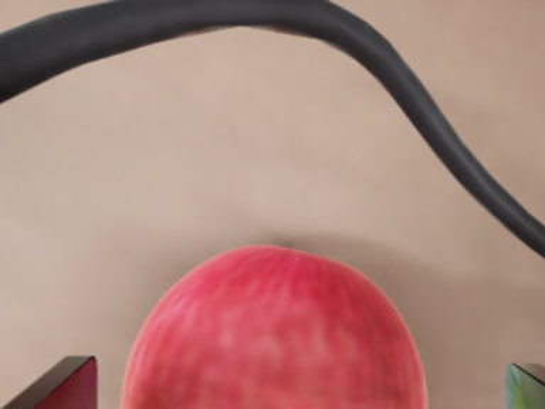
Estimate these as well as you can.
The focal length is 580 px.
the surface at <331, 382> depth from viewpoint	118 mm
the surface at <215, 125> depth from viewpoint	186 mm
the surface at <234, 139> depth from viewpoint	186 mm
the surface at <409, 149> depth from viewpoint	187 mm
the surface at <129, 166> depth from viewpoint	186 mm
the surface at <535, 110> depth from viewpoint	187 mm
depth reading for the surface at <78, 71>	185 mm
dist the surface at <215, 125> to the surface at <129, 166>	30 mm
